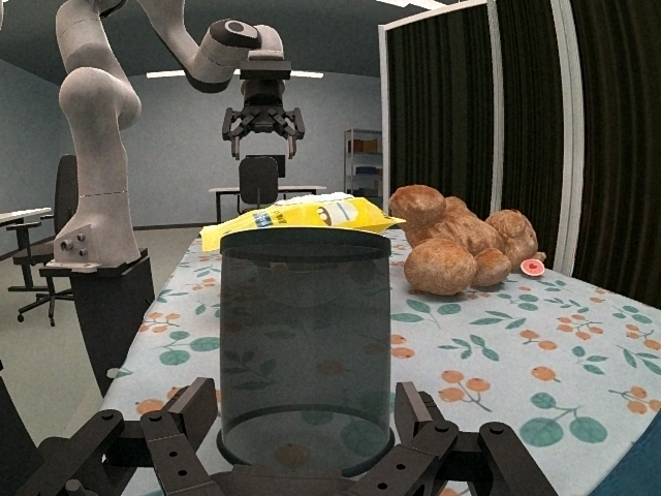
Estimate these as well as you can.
1. distance camera the brown teddy bear @ 493,250
[cm]
48.2 cm
2. distance camera the point at 102,444
[cm]
7.2 cm
3. distance camera the point at 460,310
[cm]
39.3 cm
4. distance camera the point at 203,462
[cm]
15.7 cm
5. distance camera the point at 439,242
[cm]
43.1 cm
6. distance camera the point at 530,345
[cm]
29.0 cm
